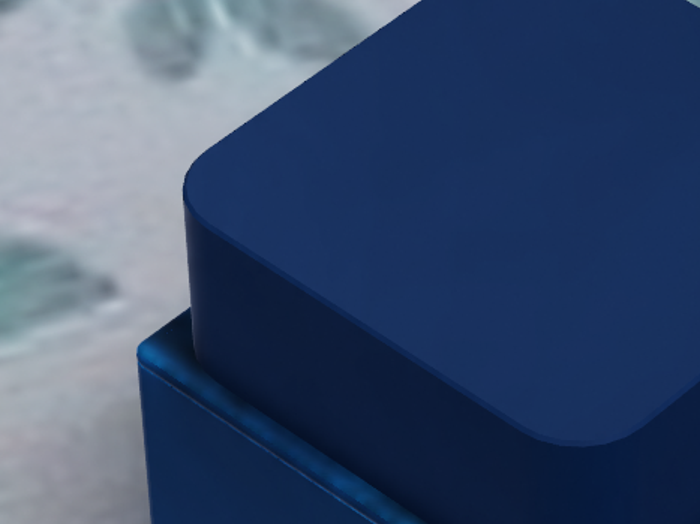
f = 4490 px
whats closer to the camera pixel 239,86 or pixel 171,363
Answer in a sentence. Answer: Weighing pixel 239,86 against pixel 171,363 for camera distance, the nearer is pixel 171,363.
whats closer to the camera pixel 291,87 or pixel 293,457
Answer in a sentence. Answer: Weighing pixel 291,87 against pixel 293,457 for camera distance, the nearer is pixel 293,457.
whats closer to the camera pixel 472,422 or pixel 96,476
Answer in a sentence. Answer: Weighing pixel 472,422 against pixel 96,476 for camera distance, the nearer is pixel 472,422.
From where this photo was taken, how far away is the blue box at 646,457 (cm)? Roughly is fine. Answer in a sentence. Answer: Along the camera's viewing axis, the blue box at 646,457 is 42 centimetres out.
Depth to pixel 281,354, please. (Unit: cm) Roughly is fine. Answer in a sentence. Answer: Pixel 281,354 lies at roughly 44 centimetres from the camera.
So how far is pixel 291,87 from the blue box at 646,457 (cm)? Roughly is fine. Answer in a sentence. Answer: In the real scene, pixel 291,87 and the blue box at 646,457 are separated by 14 centimetres, point to point.
